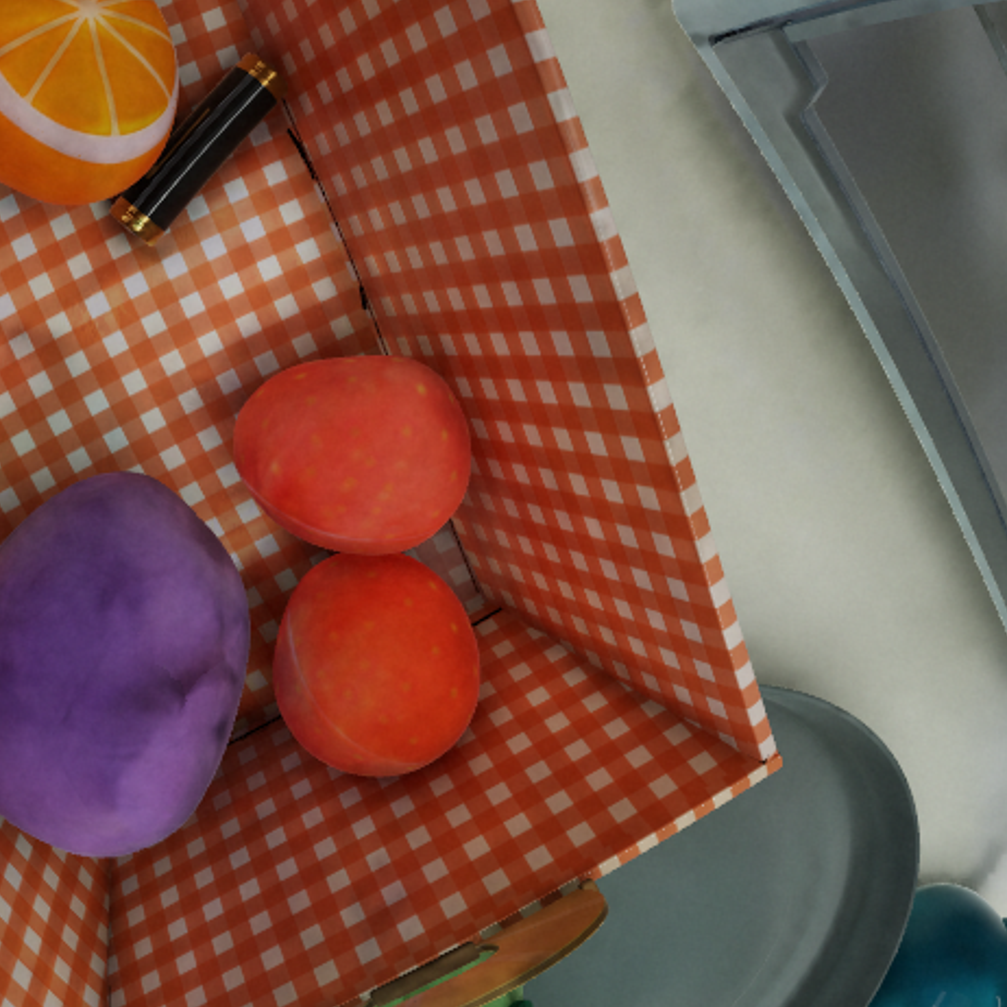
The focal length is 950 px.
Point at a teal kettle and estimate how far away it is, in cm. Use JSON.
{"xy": [938, 995], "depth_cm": 36.1}
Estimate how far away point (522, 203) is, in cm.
15.9
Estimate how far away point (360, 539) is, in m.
0.208
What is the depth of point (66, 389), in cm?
20.3
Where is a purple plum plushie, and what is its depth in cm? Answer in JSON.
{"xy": [112, 622], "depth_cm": 16.5}
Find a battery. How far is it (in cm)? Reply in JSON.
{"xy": [188, 171], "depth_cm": 18.9}
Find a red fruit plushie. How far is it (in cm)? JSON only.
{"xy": [393, 456], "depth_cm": 19.7}
